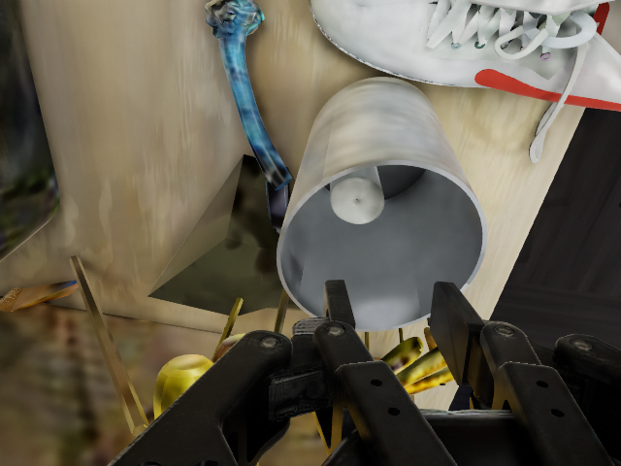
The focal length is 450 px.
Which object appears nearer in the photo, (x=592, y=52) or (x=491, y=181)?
(x=592, y=52)

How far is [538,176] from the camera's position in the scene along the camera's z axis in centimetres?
33.2

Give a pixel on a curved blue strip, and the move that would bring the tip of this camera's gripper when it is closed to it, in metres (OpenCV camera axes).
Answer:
(243,22), offset (-0.071, -0.158, 0.107)

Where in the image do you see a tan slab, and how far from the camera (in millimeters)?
(29, 293), 436 millimeters

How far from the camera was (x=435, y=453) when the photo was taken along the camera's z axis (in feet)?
0.249

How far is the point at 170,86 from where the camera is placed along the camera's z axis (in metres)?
0.326

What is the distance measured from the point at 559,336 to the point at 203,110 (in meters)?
1.554

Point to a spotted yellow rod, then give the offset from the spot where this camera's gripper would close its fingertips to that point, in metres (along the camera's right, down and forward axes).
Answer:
(398, 363), offset (0.026, 0.054, 0.104)

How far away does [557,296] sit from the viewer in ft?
4.669

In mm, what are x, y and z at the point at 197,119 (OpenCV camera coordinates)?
(-85, -85, 337)

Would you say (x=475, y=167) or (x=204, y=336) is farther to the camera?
(x=204, y=336)

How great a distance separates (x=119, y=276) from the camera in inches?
16.78

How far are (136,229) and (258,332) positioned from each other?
12.18 inches

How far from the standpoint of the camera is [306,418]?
375 mm

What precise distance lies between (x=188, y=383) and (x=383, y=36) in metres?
0.214

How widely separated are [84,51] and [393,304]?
0.906 feet

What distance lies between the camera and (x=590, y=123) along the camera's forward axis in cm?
113.6

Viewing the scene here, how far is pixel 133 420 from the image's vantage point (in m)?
0.224

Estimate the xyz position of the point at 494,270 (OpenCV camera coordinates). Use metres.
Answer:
(0.156, 0.032, 0.379)

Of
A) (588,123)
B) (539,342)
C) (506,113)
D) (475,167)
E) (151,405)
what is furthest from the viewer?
(539,342)
